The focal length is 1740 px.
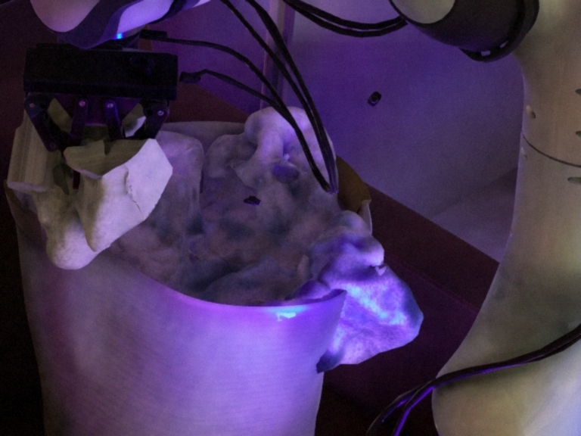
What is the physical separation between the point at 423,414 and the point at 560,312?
100.2 cm

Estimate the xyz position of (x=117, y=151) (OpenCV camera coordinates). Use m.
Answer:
(-0.161, -0.062, 1.622)

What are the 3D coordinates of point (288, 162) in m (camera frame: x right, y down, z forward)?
(-0.002, -0.065, 2.047)

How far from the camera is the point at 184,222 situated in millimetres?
2017

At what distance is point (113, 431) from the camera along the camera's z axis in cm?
196.8

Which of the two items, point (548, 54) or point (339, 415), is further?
point (339, 415)

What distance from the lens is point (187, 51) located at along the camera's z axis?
101.18 inches

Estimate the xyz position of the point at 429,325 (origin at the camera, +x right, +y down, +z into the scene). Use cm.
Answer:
(16.8, 13.0, 210.6)

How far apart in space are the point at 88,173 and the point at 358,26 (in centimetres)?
38.8

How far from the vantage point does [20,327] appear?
2.169m

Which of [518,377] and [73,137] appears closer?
[518,377]

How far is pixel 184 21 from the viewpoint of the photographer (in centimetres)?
253.3

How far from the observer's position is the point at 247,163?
207.8 cm

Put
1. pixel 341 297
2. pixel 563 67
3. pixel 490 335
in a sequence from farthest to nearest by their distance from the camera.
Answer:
pixel 341 297, pixel 490 335, pixel 563 67

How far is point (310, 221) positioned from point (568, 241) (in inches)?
34.80

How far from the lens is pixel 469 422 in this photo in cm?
120.6

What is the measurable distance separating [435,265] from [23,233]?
19.50 inches

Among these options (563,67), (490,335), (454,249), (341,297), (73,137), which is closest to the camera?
(563,67)

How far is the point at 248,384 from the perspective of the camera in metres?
1.892

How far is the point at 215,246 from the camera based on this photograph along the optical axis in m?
2.109

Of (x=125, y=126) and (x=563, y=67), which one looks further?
(x=125, y=126)

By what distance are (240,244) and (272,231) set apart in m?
0.053

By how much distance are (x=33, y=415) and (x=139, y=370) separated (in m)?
0.327
